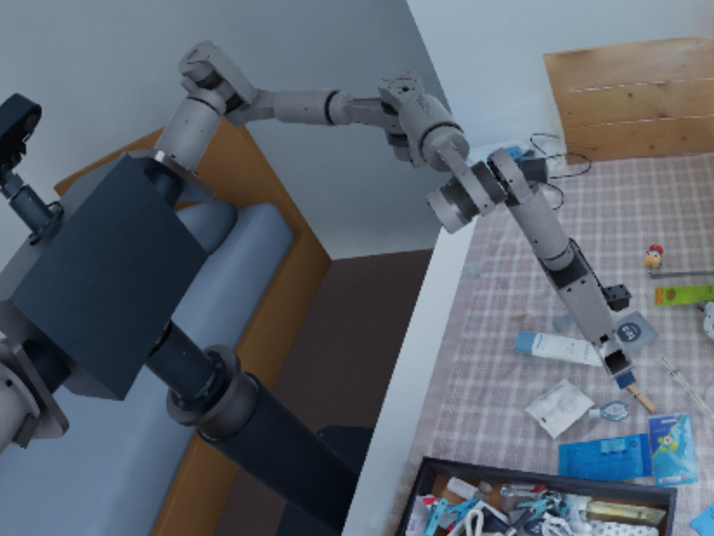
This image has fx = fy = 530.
### How far would I have to move to get from pixel (685, 476) to the blue packet at (669, 431) in a straight line? Measure in centimeters. Round it.
7

### camera to the white packet at (558, 417) distance pls
Measure in centimeters. Round it.
68

### i need the depth for the blue packet at (669, 431)
Measure in centimeters. Round it.
59

### Quick one: pixel (191, 226) nearer the lens than the white sunscreen tube at (588, 354)? Return a boolean.
false

### Which is closer to where the photo was taken from, pixel (685, 476) or pixel (85, 472)?
pixel (685, 476)

### When you look at this picture and think about how far things are from the camera, which would you say is nearer, pixel (11, 281) or pixel (203, 186)?
pixel (11, 281)

### What's the distance to pixel (382, 117) from the camera position? Measure in centimeters. Round it.
74

